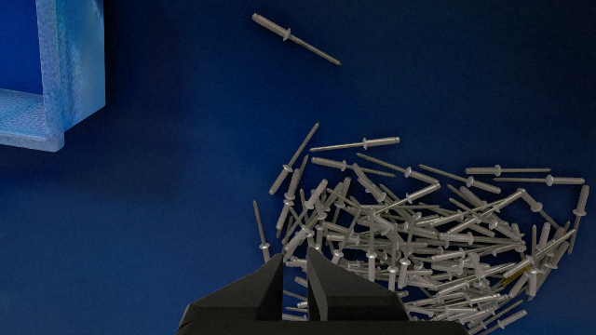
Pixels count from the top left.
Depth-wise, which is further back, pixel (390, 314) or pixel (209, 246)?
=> That would be pixel (209, 246).
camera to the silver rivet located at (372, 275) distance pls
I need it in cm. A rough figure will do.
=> Somewhere near 23 cm.
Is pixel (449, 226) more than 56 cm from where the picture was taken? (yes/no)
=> No.
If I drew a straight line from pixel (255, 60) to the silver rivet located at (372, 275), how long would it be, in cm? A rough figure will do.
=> approx 13 cm
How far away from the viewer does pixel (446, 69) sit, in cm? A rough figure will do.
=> Around 20 cm.
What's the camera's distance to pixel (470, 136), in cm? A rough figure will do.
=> 21 cm from the camera.
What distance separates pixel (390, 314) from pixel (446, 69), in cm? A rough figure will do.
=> My estimate is 14 cm.
